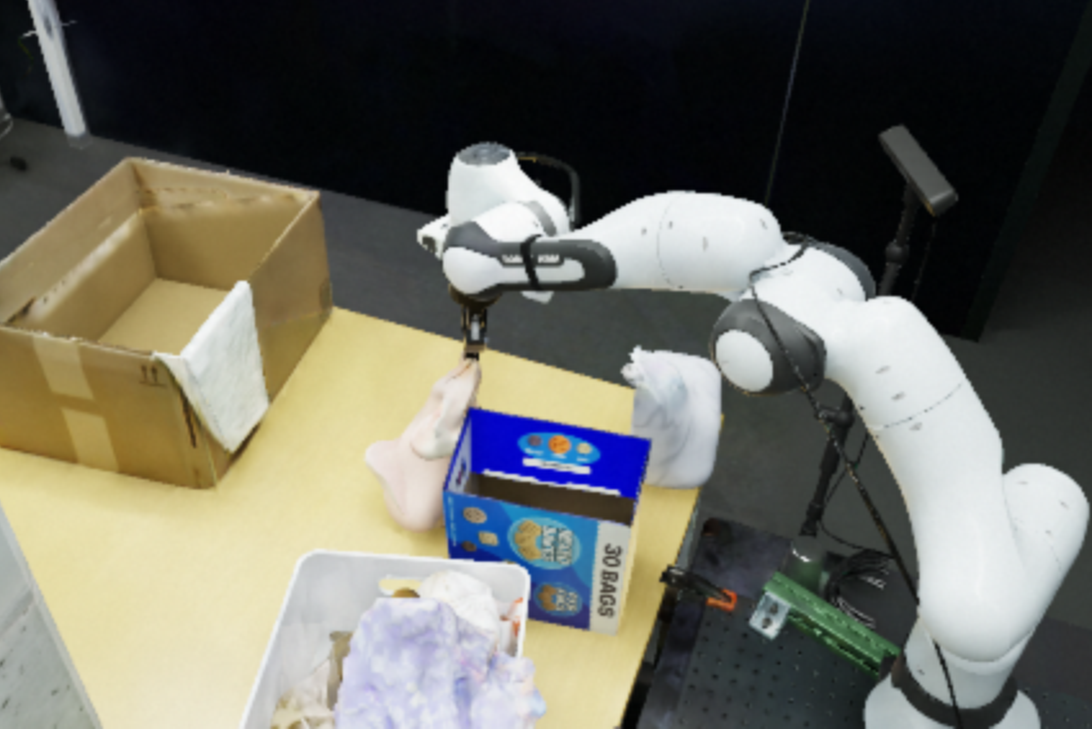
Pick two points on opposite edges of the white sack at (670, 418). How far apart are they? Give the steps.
Physical size ≈ 22.8 cm
Opposite edges: (670, 352), (670, 489)
Apparent size = 489 - 352 = 137 px
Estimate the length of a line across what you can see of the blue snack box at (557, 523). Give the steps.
Physical size ≈ 25.0 cm
Opposite edges: (443, 502), (635, 538)
Apparent size = sqrt((635 - 443)^2 + (538 - 502)^2) = 195 px
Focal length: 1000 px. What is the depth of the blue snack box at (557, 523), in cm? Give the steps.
Distance = focal length * physical size / apparent size = 1000 * 25.0 / 195 = 128.2 cm
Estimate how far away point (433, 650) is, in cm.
110.7
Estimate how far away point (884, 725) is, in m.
1.199
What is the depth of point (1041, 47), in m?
2.605
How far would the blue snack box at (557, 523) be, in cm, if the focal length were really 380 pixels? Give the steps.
Distance = focal length * physical size / apparent size = 380 * 25.0 / 195 = 48.7 cm
